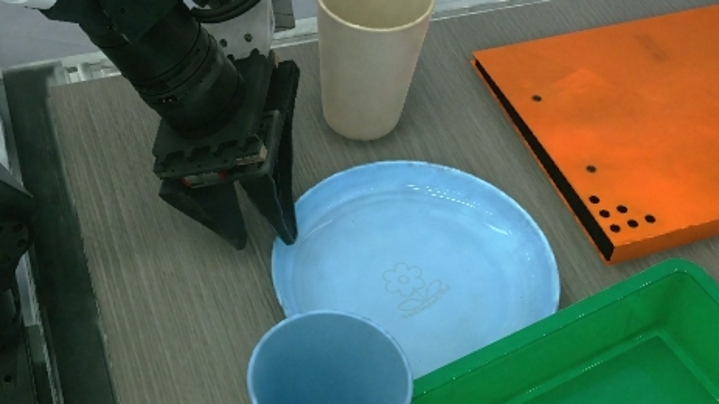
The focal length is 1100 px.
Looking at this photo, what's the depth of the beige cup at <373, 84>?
approximately 32.3 in
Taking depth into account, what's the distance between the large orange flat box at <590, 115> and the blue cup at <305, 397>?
approximately 14.7 in
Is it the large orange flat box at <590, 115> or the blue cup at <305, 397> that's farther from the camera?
the large orange flat box
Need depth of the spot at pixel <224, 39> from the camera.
approximately 29.3 in
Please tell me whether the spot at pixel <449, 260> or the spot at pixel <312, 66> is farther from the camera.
the spot at pixel <312, 66>
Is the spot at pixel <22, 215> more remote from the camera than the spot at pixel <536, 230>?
no
